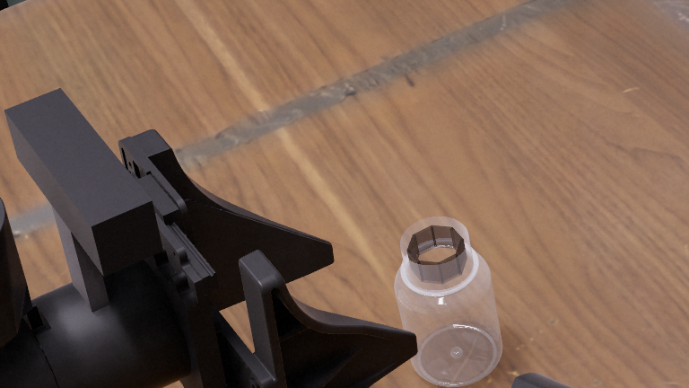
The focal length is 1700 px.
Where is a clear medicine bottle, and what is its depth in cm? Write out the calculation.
Pixel: (457, 296)
Opposite edges: (399, 309), (494, 293)
Span in pixels = √((494 - 399)² + (309 - 293)²) = 96 px
True span ≈ 4.5 cm
Distance = focal length · true span / span in pixels = 1700 · 4.5 / 96 = 79.7 cm
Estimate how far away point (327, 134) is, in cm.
96.9
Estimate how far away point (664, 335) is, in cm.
81.6
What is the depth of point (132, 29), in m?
1.079
